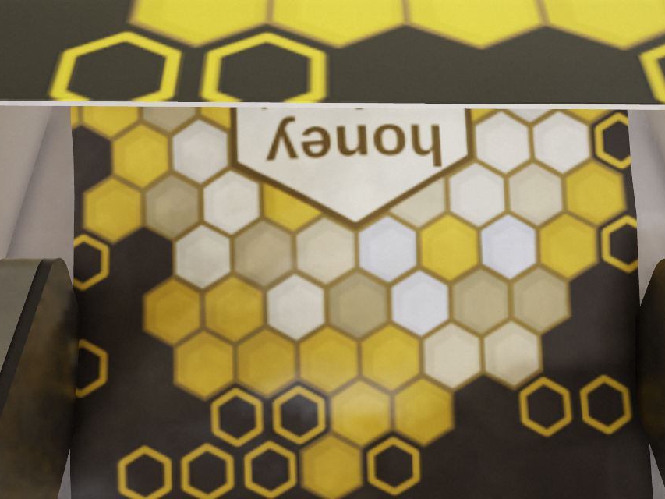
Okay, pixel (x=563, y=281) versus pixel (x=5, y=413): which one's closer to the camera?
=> Pixel (x=5, y=413).
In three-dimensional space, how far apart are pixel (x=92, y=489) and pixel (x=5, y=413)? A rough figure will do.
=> 3 centimetres.
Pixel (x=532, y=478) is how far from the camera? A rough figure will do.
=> 11 centimetres.
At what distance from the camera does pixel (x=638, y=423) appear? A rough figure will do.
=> 11 centimetres.
